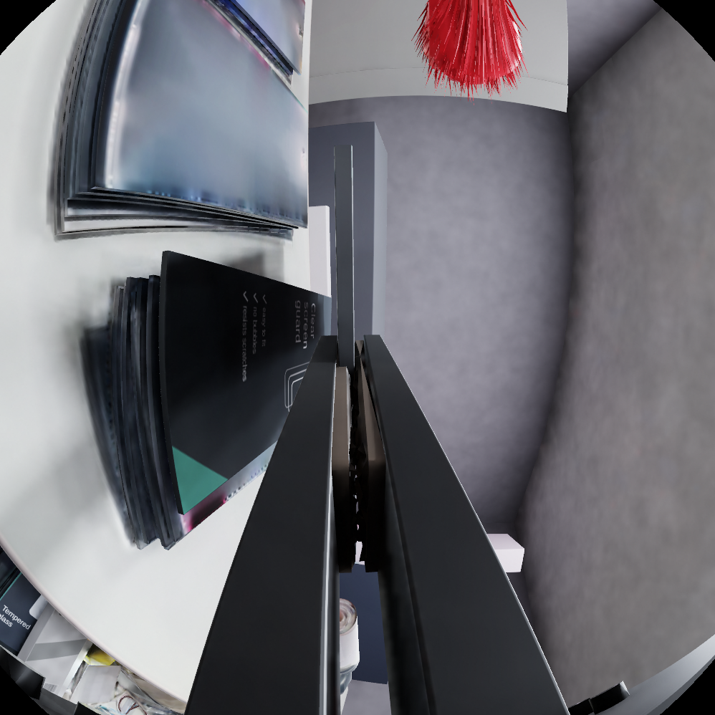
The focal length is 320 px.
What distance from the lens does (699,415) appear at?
37.00 inches

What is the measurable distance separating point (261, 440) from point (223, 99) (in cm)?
16.7

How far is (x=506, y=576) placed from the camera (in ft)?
0.06

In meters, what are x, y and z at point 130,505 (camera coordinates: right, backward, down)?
(-0.089, -0.095, 0.058)

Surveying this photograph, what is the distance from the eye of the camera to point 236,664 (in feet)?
0.04

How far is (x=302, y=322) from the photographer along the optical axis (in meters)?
0.21

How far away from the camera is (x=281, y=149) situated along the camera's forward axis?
0.565 feet

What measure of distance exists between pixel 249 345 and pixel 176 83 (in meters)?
0.12

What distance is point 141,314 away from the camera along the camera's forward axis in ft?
0.27

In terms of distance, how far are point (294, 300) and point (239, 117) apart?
0.11 m

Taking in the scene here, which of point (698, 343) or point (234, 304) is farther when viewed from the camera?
point (698, 343)

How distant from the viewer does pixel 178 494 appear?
0.09 metres

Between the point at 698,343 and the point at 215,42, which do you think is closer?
the point at 215,42

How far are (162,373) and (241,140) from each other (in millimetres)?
120

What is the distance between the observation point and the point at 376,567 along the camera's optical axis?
1.68 inches

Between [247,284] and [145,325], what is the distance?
0.06 m

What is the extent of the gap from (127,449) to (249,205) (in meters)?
0.13

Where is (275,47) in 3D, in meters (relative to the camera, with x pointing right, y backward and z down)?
(-0.058, -0.150, -0.223)

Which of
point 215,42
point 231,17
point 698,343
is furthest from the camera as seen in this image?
point 698,343

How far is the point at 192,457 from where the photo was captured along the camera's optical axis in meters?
0.10

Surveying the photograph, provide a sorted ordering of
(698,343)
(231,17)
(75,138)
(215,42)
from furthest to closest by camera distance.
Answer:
(698,343), (231,17), (215,42), (75,138)

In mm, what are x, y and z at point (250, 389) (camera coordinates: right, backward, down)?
(-49, -142, 15)
